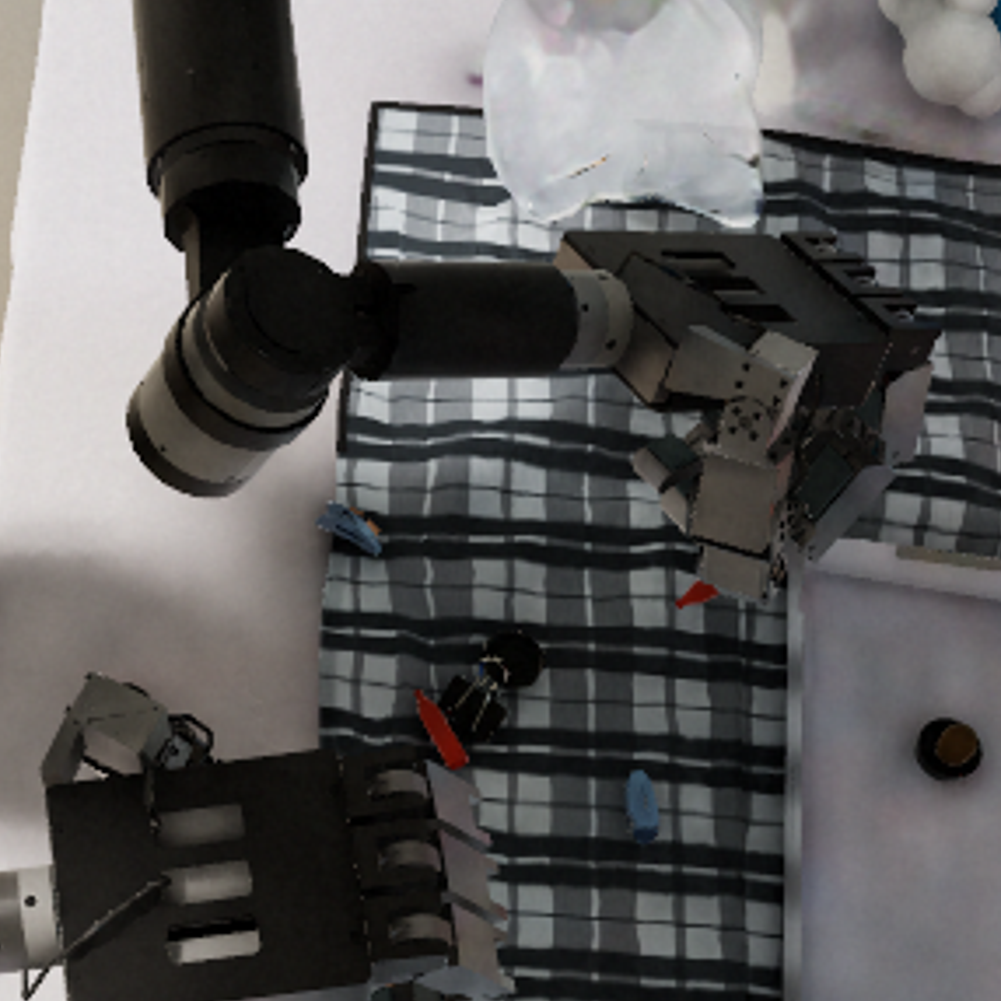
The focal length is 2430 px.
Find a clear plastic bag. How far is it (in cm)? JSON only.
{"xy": [600, 96], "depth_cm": 139.0}
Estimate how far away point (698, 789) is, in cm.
123.4
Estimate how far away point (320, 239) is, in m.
1.384
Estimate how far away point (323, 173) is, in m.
1.404
